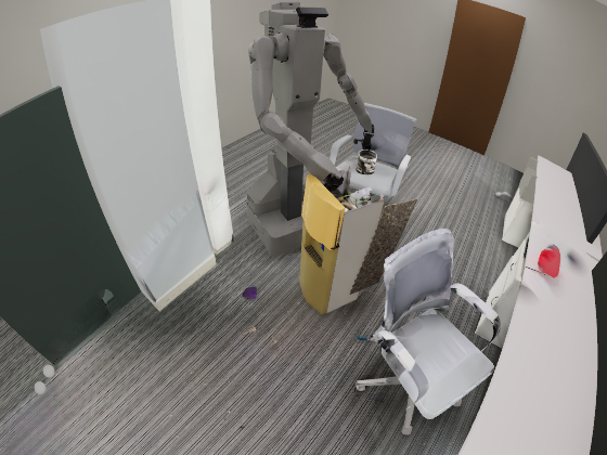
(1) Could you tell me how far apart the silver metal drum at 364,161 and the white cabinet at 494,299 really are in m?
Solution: 1.38
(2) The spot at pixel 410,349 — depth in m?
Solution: 1.39
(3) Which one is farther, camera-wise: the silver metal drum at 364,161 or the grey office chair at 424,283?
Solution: silver metal drum
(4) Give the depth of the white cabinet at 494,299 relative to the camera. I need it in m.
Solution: 1.76
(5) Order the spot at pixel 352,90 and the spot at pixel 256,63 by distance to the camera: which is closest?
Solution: spot at pixel 256,63
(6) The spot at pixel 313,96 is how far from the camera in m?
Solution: 1.67
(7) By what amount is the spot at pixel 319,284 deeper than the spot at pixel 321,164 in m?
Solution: 0.33
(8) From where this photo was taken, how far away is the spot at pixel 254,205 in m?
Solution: 2.32
